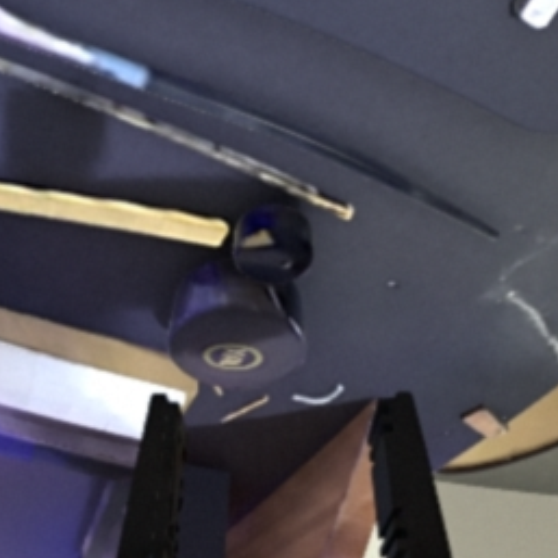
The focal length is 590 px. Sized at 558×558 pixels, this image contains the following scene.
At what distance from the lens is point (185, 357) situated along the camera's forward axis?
0.725 ft

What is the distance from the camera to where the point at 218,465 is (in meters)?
0.365

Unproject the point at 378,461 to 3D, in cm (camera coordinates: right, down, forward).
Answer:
(2.0, 3.6, 11.1)

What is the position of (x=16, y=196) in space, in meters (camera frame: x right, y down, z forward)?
(-0.091, -0.029, 0.188)

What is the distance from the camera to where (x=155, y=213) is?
7.76 inches

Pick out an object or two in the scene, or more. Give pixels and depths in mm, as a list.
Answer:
- paintbrush (150, 79): 156 mm
- dark round tin (268, 337): 211 mm
- pale wooden stick (170, 220): 198 mm

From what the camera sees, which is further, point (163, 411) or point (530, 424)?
point (530, 424)

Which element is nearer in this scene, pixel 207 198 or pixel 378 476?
pixel 378 476

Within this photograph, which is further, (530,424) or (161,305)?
(530,424)

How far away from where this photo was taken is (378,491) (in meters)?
0.109

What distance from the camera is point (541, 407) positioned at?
117.8 cm

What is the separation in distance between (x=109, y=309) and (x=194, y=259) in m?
0.051

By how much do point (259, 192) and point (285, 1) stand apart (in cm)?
7.8

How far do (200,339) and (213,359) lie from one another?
0.52 inches

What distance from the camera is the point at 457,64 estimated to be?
0.140 metres

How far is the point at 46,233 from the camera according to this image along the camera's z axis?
21.1 cm

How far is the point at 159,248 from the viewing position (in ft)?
0.714

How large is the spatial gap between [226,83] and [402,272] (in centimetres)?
10.4
